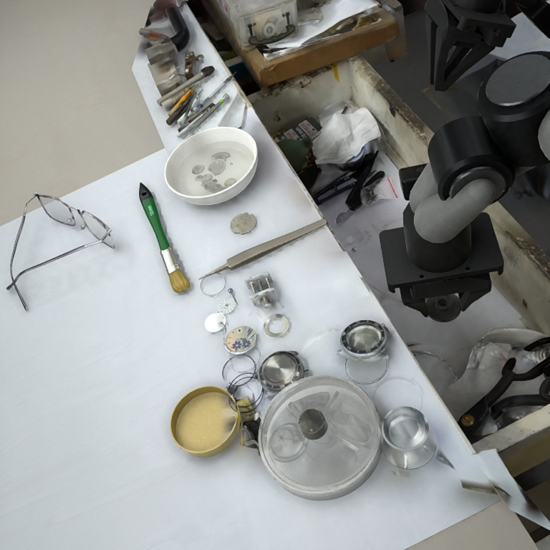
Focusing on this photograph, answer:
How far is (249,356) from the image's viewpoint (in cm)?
56.0

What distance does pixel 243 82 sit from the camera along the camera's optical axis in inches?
38.85

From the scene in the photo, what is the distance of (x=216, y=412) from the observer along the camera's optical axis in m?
0.537

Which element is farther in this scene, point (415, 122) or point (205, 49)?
point (205, 49)

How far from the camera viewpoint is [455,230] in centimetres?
51.3

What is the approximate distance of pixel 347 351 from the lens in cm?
52.5

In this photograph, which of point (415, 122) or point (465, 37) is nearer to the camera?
point (465, 37)

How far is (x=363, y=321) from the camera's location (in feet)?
1.779

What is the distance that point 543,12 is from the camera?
698 mm

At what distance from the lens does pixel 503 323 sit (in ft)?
2.349

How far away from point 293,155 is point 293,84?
0.109 meters

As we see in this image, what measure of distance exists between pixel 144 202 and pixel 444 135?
1.127ft

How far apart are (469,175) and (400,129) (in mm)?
386

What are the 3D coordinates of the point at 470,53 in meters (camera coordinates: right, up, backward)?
(0.221, 0.251, -0.729)

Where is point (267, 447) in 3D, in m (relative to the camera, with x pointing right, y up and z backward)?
(-0.006, -0.137, -0.508)

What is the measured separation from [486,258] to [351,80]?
471 mm

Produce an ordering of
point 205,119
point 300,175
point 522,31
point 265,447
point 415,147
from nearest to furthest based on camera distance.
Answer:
1. point 265,447
2. point 205,119
3. point 415,147
4. point 300,175
5. point 522,31
